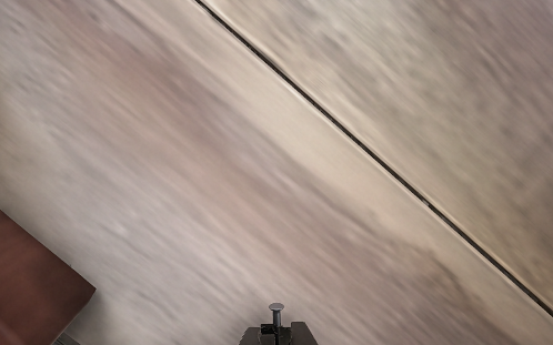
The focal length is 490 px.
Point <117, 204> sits 97 mm from the camera.
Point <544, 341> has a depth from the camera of 103 mm.
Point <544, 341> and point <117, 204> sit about 92 mm from each other.
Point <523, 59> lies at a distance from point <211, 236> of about 69 mm.
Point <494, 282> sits 101 mm from the camera.
